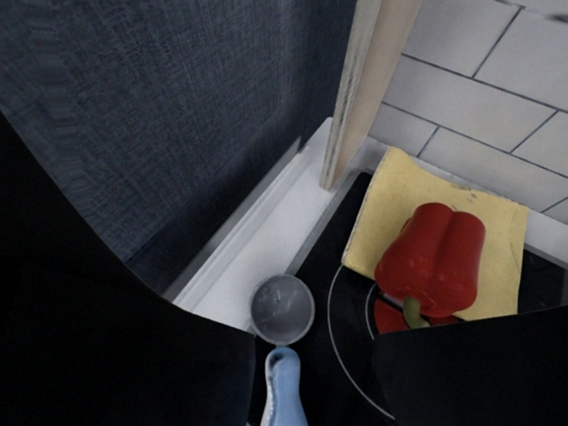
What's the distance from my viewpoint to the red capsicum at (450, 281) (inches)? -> The depth is 4.7 inches.
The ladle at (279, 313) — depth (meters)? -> Depth: 0.158 meters.
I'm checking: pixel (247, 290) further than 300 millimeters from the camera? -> no
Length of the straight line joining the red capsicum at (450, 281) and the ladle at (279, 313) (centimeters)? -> About 9.3 centimeters apart.
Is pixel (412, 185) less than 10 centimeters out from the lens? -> no
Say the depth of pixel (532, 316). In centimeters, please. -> Looks like 3.3 centimeters.
